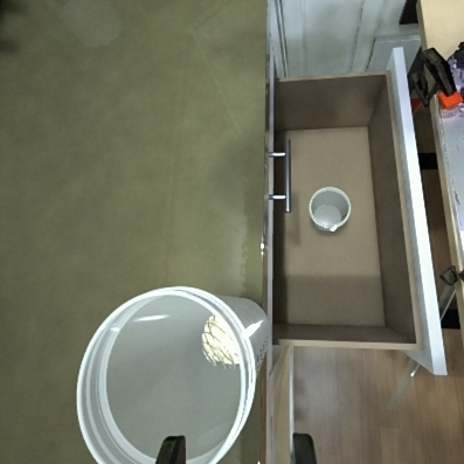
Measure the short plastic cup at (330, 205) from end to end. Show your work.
Physical size ≈ 10.0 cm
Opposite edges: (330, 187), (330, 230)
Apparent size = 230 - 187 = 43 px
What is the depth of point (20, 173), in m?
0.435
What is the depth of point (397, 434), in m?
1.042
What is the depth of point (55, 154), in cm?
43.7
